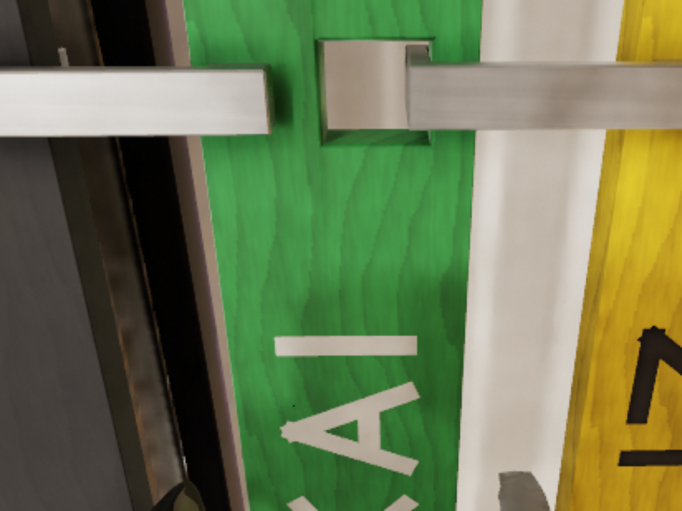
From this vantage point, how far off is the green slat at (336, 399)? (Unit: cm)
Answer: About 11 centimeters
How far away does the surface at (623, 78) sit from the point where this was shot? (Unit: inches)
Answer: About 3 inches
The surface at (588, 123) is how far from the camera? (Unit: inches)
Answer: About 3 inches
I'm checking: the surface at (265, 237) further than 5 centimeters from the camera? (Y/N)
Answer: Y
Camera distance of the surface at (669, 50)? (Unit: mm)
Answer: About 82 millimeters
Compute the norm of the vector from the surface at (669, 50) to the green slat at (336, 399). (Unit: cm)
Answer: About 7 centimeters
